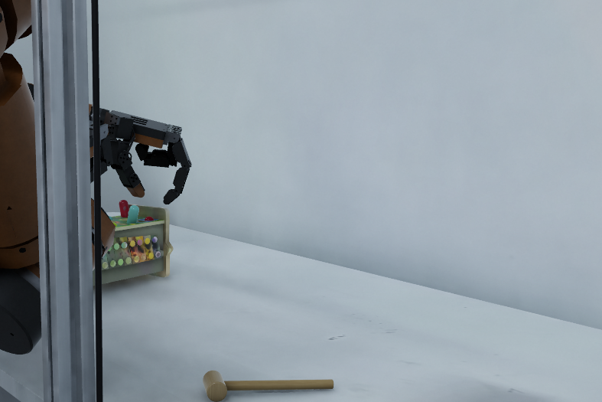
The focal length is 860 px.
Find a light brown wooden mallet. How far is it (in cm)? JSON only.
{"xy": [216, 380], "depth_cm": 101.4}
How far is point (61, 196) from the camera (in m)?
0.61
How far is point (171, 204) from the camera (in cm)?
243.4
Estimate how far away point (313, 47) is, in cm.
189.4
